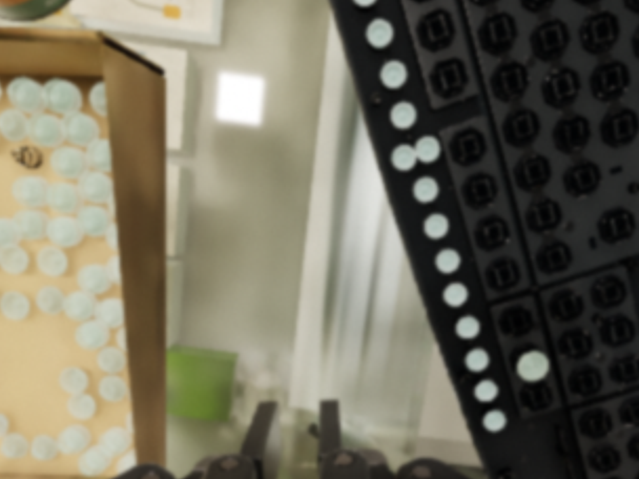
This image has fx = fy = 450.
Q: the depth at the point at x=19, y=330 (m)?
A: 0.212 m
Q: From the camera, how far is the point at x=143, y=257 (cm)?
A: 18.3 cm
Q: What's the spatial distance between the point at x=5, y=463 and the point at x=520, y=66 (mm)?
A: 303 mm
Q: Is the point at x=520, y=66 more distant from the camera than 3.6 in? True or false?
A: true
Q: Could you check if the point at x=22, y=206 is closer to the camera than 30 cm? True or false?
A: true
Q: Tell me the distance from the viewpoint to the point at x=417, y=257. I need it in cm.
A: 19.7 cm
